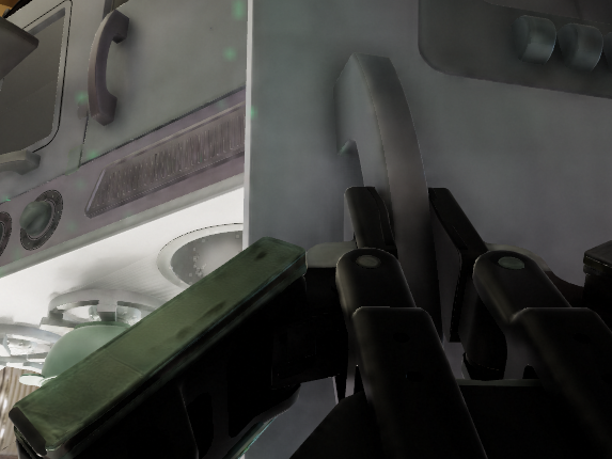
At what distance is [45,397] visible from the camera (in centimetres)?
8.3

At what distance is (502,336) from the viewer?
0.130 metres

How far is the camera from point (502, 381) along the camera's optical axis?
10.2cm

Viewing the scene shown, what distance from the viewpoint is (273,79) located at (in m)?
0.205

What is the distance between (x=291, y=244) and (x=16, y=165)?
22.74 inches

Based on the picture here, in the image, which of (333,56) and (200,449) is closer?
(200,449)

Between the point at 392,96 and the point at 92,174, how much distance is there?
44.4 centimetres

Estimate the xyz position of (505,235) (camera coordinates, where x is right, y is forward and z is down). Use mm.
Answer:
(59, 202, 2)

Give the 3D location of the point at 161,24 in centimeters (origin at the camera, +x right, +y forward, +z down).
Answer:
(-13.3, 59.7, -19.0)

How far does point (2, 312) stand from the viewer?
0.663 m

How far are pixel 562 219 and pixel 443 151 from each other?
0.136 ft

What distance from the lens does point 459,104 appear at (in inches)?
8.70

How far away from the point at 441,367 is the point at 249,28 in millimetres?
158

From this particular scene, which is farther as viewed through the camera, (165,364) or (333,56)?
(333,56)

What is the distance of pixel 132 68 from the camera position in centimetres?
59.6

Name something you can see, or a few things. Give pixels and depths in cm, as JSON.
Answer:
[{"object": "door", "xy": [194, 49], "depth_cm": 54.9}]

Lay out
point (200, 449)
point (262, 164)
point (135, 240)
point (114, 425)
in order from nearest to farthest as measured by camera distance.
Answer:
point (114, 425), point (200, 449), point (262, 164), point (135, 240)

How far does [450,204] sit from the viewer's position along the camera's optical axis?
0.158 metres
